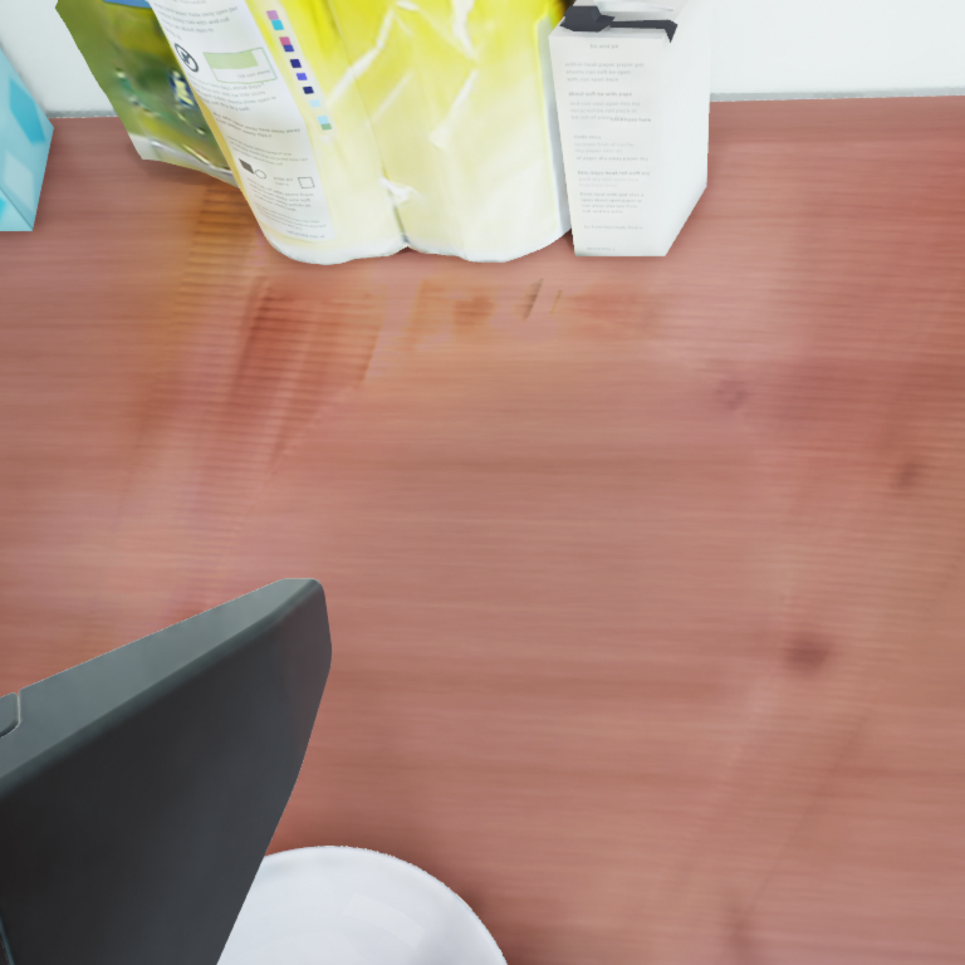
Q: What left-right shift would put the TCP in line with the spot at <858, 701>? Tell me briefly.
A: About 9.4 cm right.
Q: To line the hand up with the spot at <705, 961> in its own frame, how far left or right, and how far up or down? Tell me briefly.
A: Shift 2.1 cm right and 27.0 cm down.
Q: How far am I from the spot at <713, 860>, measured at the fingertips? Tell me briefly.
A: 34.8 cm in a straight line.
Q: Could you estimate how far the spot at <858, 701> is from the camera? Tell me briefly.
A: The depth is 45.3 cm.
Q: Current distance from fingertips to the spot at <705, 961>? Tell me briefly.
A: I estimate 34.6 cm.
